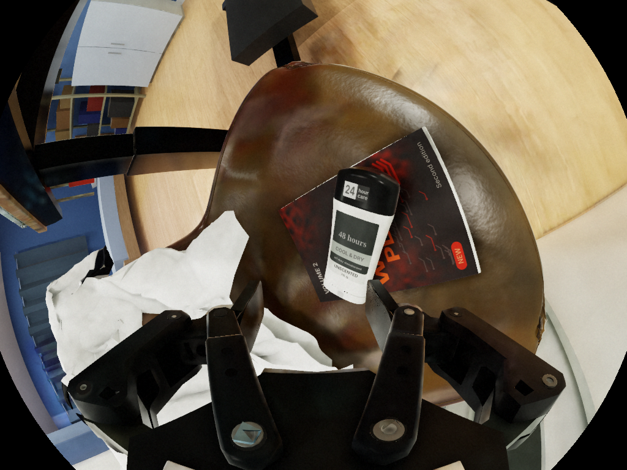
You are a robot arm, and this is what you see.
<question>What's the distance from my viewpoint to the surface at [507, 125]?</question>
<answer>0.415 m from the camera.</answer>
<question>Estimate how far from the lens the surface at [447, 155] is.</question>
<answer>0.189 m.</answer>
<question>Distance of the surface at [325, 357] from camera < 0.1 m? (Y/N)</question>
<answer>N</answer>
